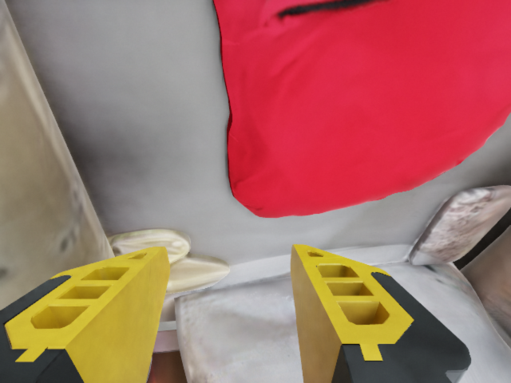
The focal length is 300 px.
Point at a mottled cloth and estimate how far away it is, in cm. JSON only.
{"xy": [468, 214], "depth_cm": 35.7}
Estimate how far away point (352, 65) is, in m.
0.189
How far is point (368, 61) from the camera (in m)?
0.188
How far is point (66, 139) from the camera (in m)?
0.229
